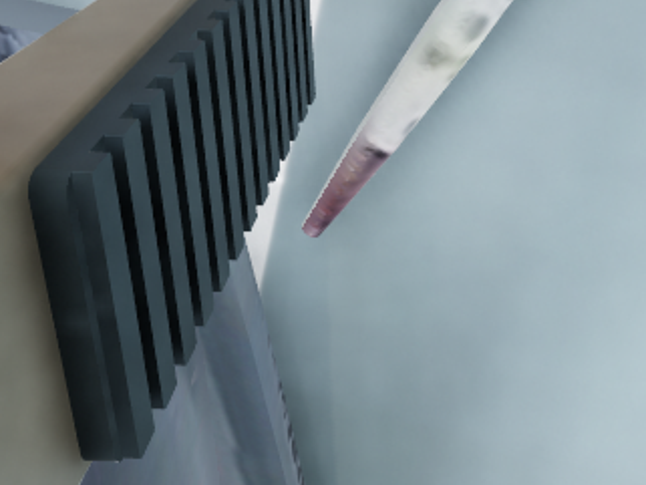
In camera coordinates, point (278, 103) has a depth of 0.09 m.
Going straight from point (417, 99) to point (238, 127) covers 0.09 m.
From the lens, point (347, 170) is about 0.17 m away.
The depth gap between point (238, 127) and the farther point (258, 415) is 0.14 m.
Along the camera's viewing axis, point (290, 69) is 0.09 m out.
